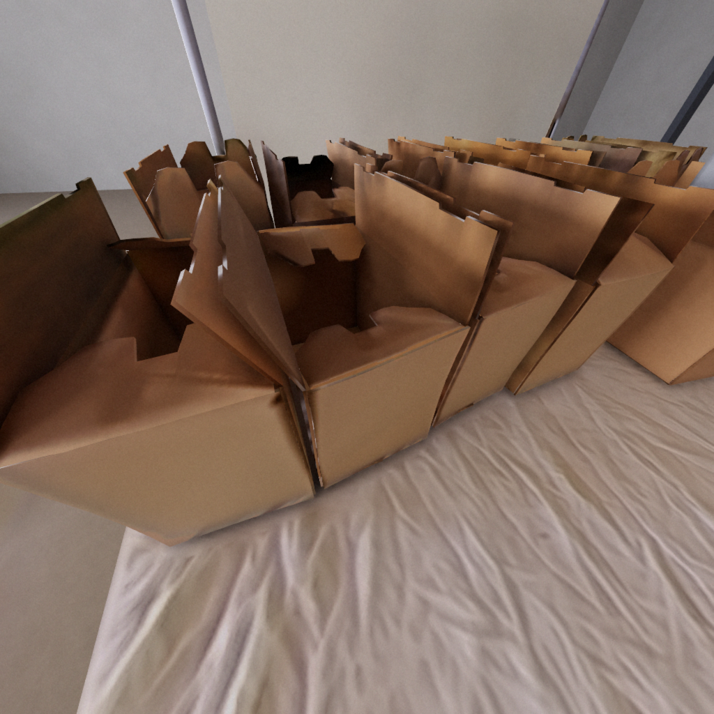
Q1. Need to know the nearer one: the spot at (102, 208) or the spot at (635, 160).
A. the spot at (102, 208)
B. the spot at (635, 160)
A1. A

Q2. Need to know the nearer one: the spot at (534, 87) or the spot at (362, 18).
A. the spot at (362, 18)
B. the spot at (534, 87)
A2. A

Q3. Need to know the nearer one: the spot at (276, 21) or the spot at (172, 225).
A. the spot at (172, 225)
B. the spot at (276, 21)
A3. A

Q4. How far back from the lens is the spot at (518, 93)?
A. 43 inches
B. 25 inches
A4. B

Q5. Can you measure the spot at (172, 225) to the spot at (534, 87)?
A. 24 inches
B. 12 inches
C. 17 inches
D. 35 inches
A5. D

